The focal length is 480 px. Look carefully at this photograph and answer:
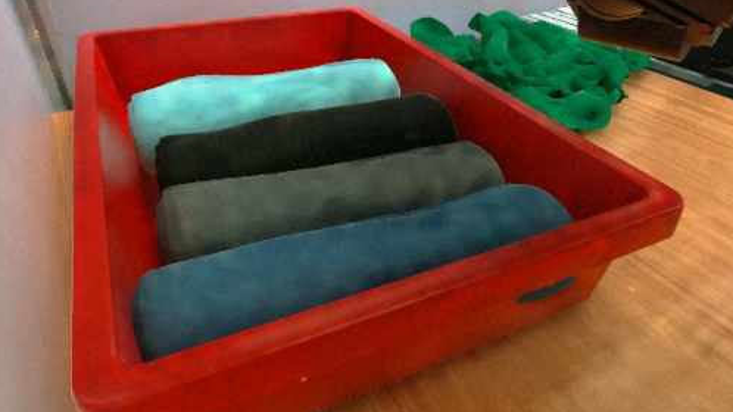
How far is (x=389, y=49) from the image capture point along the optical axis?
1.611 feet

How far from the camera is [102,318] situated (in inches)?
7.16

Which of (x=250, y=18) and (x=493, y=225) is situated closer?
(x=493, y=225)

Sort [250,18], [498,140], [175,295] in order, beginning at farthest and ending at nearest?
1. [250,18]
2. [498,140]
3. [175,295]

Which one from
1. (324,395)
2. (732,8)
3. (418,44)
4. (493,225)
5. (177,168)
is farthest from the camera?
(418,44)

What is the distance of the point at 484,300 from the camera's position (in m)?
0.21

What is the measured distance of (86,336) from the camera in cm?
17.5

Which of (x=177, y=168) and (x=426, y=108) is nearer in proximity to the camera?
(x=177, y=168)

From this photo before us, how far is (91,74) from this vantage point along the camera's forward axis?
1.242 ft

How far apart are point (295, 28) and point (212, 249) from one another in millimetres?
354

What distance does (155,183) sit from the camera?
15.75 inches

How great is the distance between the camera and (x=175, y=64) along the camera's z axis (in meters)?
0.50

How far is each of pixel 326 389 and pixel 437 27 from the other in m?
0.59

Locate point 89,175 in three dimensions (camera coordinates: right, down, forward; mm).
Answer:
(-149, -16, 261)

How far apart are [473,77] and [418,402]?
0.26 m

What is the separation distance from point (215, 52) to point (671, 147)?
0.47m

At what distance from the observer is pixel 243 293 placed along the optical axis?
8.28 inches

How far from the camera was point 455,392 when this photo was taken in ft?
0.83

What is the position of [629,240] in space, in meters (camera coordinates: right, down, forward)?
(0.132, 0.017, 0.241)

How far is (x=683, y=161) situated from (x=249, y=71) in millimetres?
451

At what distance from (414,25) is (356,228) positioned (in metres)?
0.51

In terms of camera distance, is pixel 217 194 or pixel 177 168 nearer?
pixel 217 194

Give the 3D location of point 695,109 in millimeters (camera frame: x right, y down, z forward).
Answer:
(377, -110, 550)
